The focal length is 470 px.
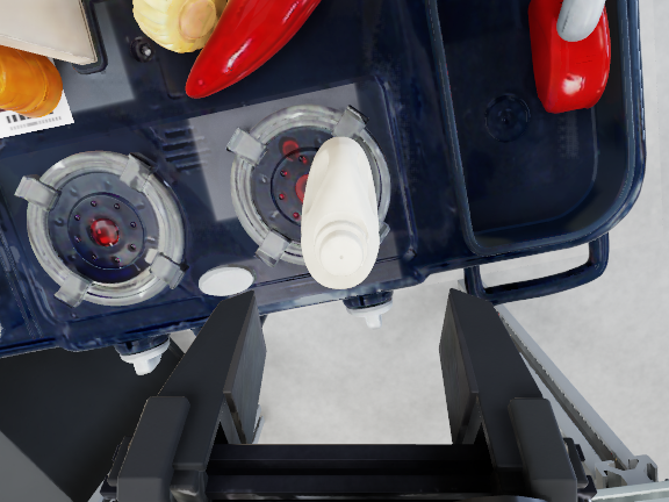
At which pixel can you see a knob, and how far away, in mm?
(151,360), 279 mm

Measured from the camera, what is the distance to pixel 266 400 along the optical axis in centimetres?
87.3

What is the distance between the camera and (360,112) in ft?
0.727

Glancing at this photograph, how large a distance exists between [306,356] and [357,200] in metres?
0.728

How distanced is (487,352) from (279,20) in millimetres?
163

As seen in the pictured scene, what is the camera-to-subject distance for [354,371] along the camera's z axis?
850 millimetres

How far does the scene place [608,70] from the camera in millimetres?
220

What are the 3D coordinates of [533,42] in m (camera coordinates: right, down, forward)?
(0.104, -0.108, 0.237)

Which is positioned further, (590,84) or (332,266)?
(590,84)

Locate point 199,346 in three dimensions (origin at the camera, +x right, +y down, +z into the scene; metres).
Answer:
(-0.031, 0.022, 0.110)

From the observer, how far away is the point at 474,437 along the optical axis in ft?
0.332

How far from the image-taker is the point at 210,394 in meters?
0.100

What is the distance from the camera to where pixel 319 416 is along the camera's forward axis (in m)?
0.876

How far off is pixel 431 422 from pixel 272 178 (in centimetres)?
75.8

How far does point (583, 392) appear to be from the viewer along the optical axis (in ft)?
2.756

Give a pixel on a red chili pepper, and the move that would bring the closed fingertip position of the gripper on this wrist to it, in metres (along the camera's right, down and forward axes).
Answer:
(224, 55), offset (-0.053, -0.105, 0.075)

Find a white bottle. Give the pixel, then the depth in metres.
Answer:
(346, 262), 0.140 metres

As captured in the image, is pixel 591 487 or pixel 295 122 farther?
pixel 295 122

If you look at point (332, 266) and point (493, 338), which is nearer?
point (493, 338)

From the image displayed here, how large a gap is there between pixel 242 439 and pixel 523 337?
0.512 m
